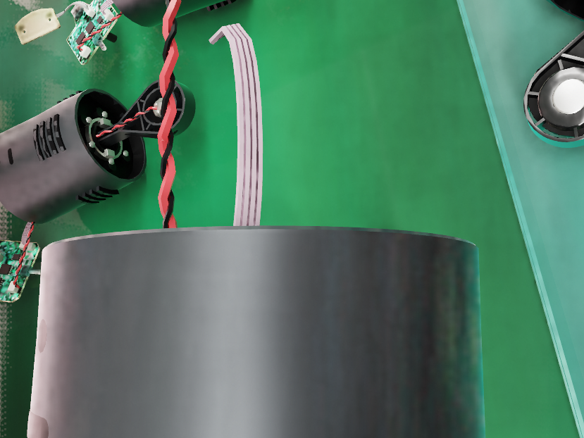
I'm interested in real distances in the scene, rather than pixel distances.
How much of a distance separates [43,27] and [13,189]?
4.73 inches

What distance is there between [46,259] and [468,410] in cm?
4.9

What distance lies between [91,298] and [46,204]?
12.01 inches

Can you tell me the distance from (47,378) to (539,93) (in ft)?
0.622

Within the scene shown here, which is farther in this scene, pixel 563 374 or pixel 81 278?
pixel 563 374

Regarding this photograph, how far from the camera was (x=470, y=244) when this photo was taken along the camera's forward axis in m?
0.072

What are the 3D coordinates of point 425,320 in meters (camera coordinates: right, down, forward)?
(0.013, 0.010, 0.063)

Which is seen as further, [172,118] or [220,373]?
[172,118]

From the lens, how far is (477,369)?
7.2cm

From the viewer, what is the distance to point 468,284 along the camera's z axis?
0.070 metres

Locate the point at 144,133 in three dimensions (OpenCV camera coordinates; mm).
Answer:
(-76, -44, 330)

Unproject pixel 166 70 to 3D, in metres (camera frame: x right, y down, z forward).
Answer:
(-0.016, -0.019, 0.079)

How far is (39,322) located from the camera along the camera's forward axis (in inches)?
2.85

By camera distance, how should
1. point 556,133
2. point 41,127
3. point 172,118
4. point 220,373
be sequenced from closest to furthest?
point 220,373, point 172,118, point 556,133, point 41,127

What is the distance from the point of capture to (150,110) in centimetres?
32.7

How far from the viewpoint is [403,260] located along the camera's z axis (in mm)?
62

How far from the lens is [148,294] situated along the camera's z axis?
0.059 m

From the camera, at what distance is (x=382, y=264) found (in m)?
0.061

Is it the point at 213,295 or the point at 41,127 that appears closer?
the point at 213,295

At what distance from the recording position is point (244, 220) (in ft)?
0.281

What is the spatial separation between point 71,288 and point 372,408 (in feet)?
0.105

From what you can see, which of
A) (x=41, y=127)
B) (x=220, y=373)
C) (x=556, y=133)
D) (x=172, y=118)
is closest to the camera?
(x=220, y=373)

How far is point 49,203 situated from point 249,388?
0.316m
